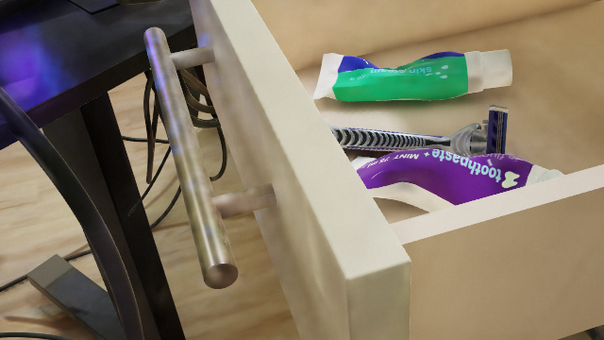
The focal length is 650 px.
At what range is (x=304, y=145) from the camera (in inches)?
8.03

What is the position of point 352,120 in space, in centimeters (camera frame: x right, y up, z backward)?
(3.0, 2.9, -38.6)

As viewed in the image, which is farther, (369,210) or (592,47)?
(592,47)

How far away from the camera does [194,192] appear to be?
0.811 ft

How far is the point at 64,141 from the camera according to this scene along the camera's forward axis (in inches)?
31.06

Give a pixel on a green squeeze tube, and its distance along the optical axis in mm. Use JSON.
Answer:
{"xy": [378, 84], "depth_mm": 387}

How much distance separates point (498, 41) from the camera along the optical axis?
44.6cm

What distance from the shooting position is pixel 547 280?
0.237m

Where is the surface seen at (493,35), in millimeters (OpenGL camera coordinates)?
(133, 93, -453)

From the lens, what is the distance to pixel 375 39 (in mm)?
443

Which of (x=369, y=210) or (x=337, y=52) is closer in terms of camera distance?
(x=369, y=210)

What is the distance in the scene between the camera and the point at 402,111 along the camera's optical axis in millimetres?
388

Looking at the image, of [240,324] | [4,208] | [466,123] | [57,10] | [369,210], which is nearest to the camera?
[369,210]

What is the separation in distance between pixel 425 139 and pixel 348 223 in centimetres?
18.4

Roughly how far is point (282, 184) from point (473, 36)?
0.282m

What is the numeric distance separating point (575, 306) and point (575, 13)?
0.285 meters

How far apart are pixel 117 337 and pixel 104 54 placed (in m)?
0.753

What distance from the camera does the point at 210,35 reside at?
0.336 m
